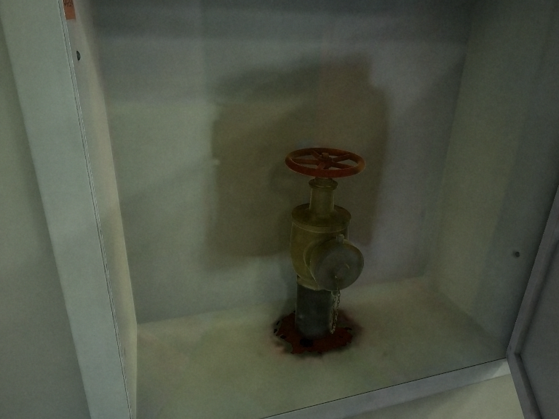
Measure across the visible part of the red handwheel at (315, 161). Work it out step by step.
Physical span ≈ 12.8 cm
Endpoints: (284, 159), (365, 166)
Span in the image = √((365 - 284)² + (166 - 159)²) = 81 px
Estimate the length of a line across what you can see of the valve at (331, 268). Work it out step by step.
Physical span ≈ 12.5 cm
Endpoints: (292, 263), (361, 272)
Span in the image = √((361 - 292)² + (272 - 263)²) = 70 px
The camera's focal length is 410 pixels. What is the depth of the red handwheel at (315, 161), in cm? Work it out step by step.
Depth = focal length · physical span / span in the image = 410 · 12.8 / 81 = 64.8 cm
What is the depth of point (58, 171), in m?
0.40
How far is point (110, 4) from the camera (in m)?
0.60
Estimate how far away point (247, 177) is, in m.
0.76
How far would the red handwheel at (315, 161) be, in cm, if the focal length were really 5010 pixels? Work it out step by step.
Depth = focal length · physical span / span in the image = 5010 · 12.8 / 81 = 791.7 cm
